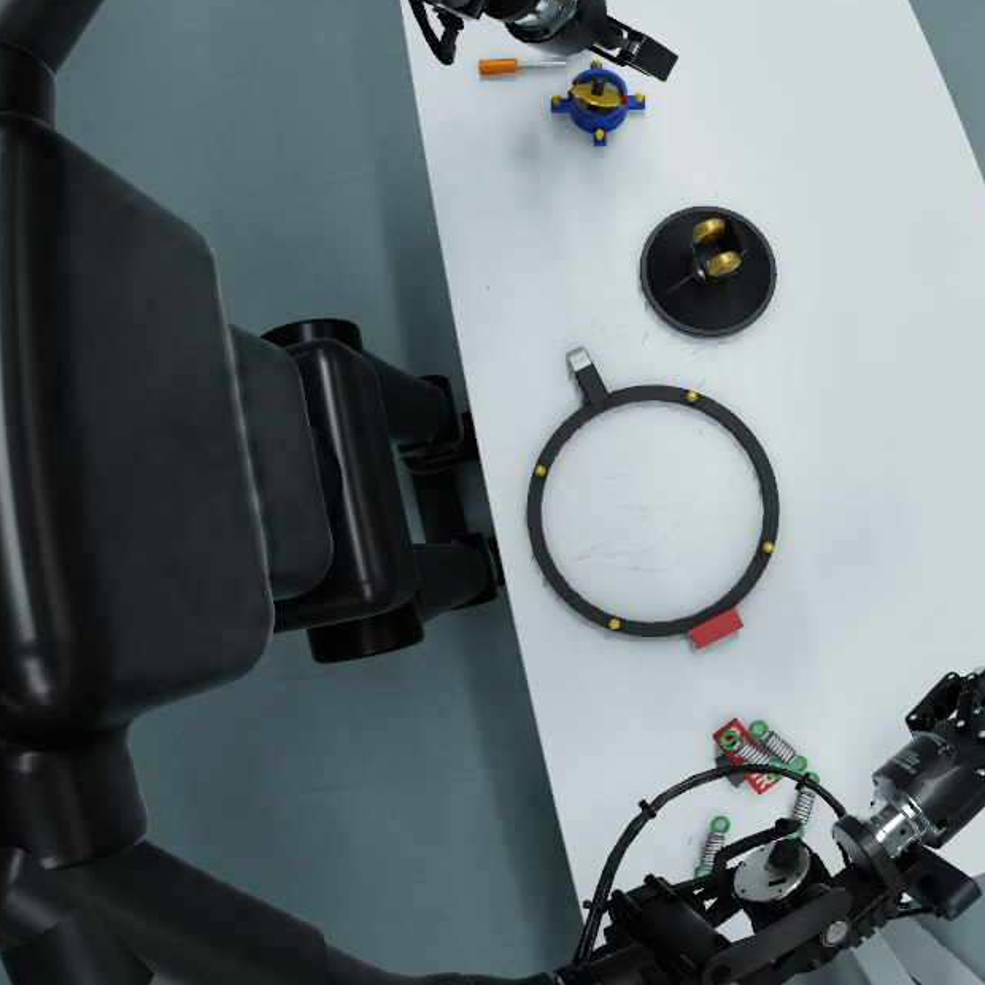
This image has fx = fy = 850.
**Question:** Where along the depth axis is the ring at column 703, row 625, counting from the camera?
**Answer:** It's about 72.2 cm away.

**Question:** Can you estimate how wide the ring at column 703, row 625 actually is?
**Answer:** About 22.8 cm, judging by the image.

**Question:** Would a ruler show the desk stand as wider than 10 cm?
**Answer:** yes

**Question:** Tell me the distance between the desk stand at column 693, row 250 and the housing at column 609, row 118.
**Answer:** Just about 16.9 cm.

